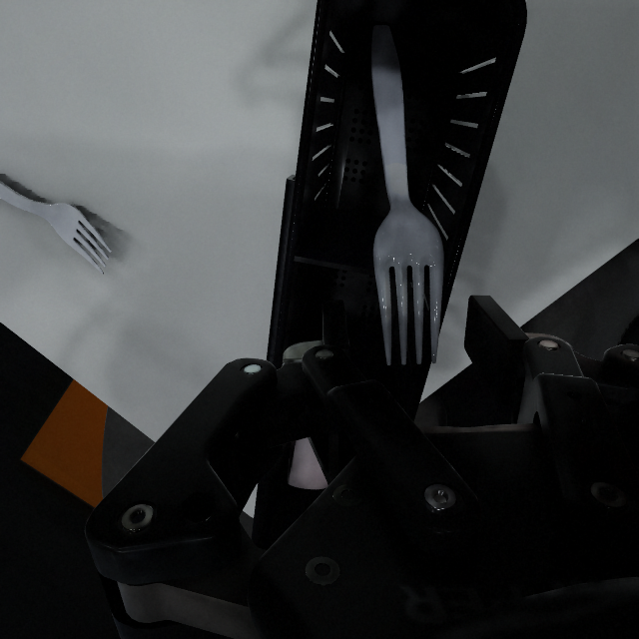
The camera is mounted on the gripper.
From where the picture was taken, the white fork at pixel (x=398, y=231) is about 17 cm away.
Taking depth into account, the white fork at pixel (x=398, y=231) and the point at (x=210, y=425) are 11 cm apart.
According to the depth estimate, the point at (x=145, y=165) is 28 cm from the camera.
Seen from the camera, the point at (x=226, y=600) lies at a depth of 7 cm.
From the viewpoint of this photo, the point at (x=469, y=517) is 7 cm away.
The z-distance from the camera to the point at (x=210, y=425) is 10 cm.
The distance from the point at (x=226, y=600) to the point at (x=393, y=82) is 20 cm.
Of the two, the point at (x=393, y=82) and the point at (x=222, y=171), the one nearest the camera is the point at (x=393, y=82).
